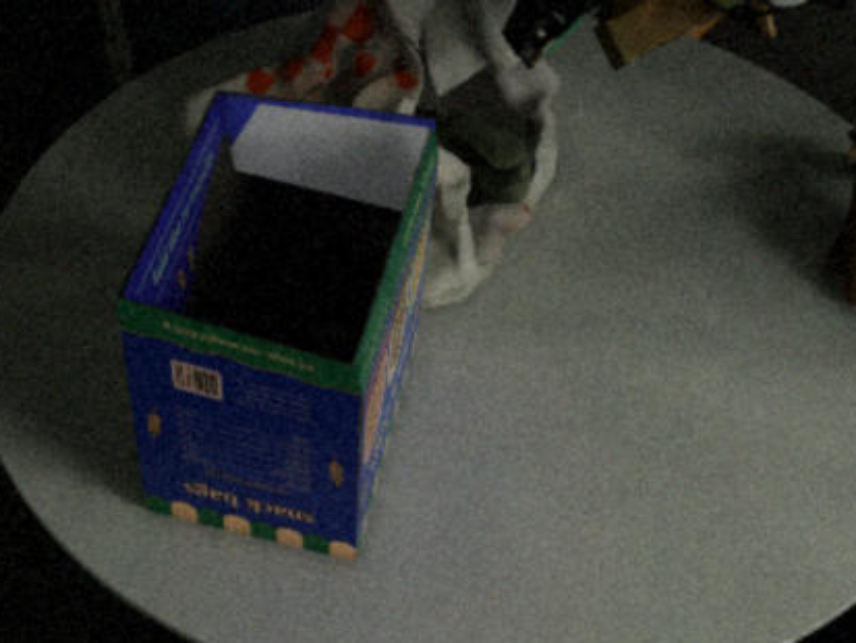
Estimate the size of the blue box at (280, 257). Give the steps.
True span ≈ 32.6 cm
Endpoints: (215, 526), (318, 102)
Span in the image = sqrt((318 - 215)^2 + (526 - 102)^2) = 436 px
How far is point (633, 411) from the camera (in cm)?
110.6
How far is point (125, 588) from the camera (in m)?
0.94
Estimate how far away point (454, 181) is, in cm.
119.3
